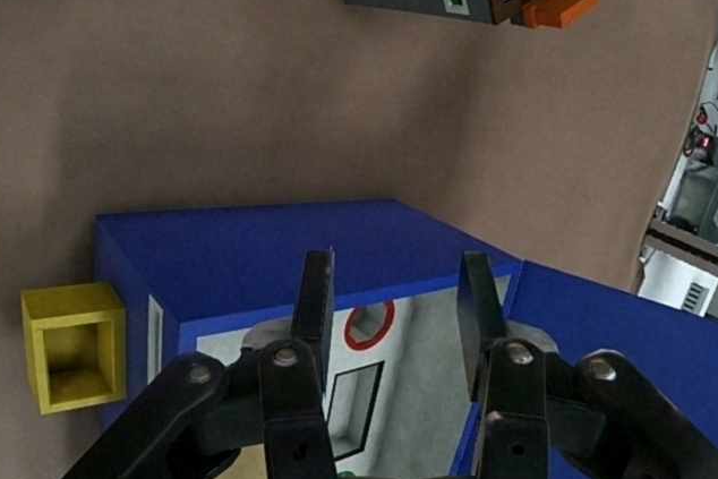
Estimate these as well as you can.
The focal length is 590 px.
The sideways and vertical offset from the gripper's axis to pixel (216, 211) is 10 cm to the left and 6 cm down.
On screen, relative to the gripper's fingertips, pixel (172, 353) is lower.
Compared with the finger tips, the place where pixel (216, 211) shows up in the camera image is higher.
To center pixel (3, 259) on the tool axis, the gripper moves 20 cm to the left and 5 cm down.
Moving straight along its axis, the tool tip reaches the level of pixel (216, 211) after 16 cm.
